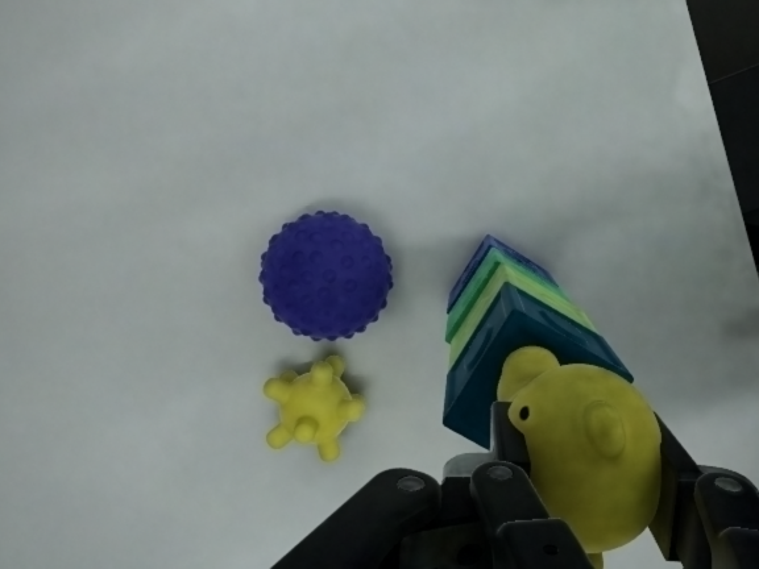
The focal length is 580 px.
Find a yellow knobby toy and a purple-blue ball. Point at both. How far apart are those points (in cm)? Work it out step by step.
Yellow knobby toy: at (319, 407), depth: about 39.8 cm
Purple-blue ball: at (343, 291), depth: about 35.0 cm
Difference across the image: about 8.4 cm
Depth difference = 39.8 - 35.0 = 4.8 cm
Straight-line distance = sqrt(difference across the image^2 + depth difference^2) = sqrt(8.4^2 + 4.8^2) = 9.7 cm
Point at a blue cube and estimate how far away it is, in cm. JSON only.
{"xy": [473, 264], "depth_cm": 39.1}
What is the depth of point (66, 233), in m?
0.424
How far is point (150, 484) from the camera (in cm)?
46.6
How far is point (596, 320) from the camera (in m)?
0.436
